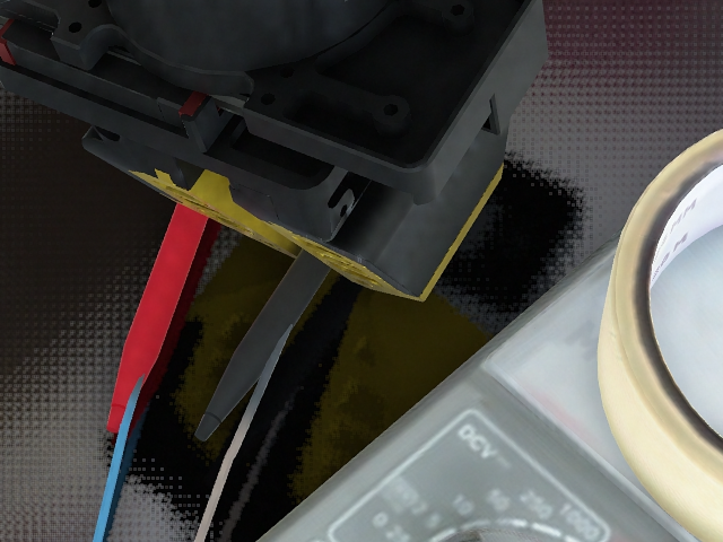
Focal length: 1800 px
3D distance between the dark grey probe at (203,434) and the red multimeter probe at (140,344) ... 0.028 meters
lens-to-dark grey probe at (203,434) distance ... 0.363 meters
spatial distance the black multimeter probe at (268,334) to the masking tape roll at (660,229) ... 0.087 meters
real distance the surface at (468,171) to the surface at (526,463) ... 0.059 meters
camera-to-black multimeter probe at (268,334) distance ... 0.370 meters
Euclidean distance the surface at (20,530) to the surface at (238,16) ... 0.130 meters
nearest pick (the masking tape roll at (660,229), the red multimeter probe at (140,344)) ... the masking tape roll
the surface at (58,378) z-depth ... 0.384 meters
